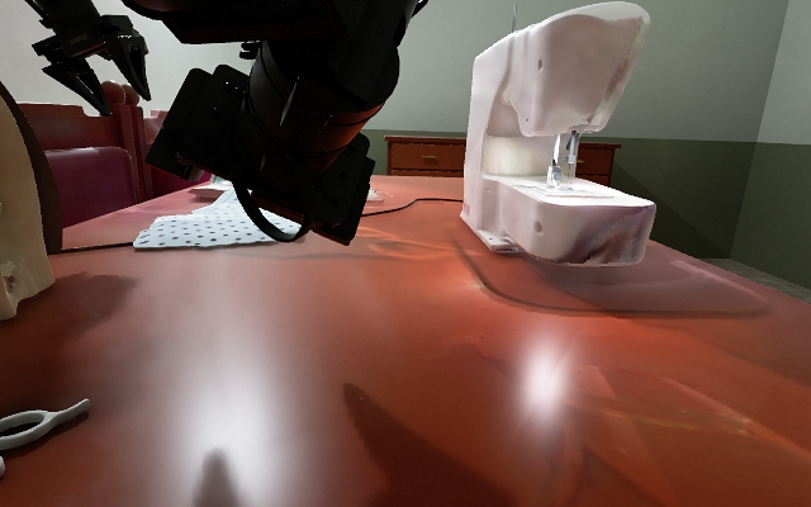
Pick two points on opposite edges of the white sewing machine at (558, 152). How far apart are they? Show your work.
True span ≈ 25.7 cm
Endpoints: (558, 14), (558, 264)
Span in pixels = 264 - 14 = 250 px
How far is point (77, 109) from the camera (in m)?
0.809
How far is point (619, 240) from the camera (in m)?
0.497
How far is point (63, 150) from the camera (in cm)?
76.9
